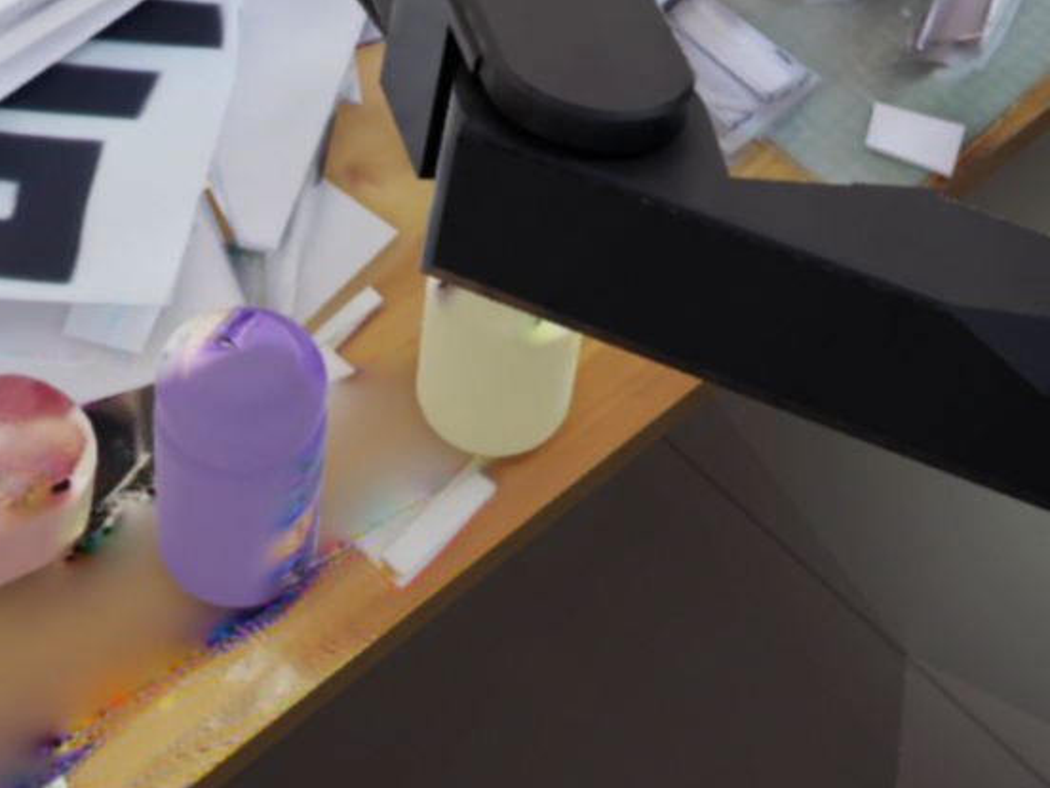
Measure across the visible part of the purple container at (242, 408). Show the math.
Real span ~ 7.6 cm
Edge pixels: (154, 455), (323, 455)
Span in pixels = 323 - 154 = 169 px
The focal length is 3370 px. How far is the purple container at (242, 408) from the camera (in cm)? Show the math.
Depth = focal length * real span / span in pixels = 3370 * 7.6 / 169 = 151.6 cm
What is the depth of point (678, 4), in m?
1.768
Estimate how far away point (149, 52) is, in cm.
172.0
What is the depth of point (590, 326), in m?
1.293
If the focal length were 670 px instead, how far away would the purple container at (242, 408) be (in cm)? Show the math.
Depth = focal length * real span / span in pixels = 670 * 7.6 / 169 = 30.1 cm
